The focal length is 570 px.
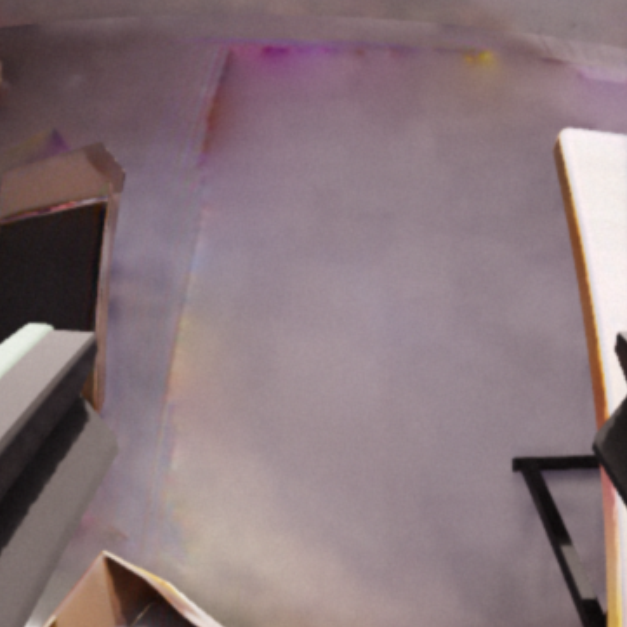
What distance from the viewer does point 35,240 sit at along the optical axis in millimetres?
829

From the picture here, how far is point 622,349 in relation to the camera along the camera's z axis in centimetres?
7.3

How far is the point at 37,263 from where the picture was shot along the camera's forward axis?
31.66 inches

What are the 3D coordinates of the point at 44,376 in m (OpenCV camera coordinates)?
(-0.034, 0.009, 0.067)

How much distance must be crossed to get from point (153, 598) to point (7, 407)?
71.4 centimetres

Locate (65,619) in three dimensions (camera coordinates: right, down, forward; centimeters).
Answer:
(-30.8, 38.6, 59.6)

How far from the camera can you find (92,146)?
84.3 centimetres

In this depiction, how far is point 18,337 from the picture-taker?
0.07 metres

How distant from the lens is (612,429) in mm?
79

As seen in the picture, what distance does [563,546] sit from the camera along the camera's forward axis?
1.941 ft

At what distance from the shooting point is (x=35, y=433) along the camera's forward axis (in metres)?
0.06

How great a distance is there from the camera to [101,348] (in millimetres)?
719

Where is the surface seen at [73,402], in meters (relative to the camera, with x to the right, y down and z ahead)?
(-0.036, 0.014, 0.081)
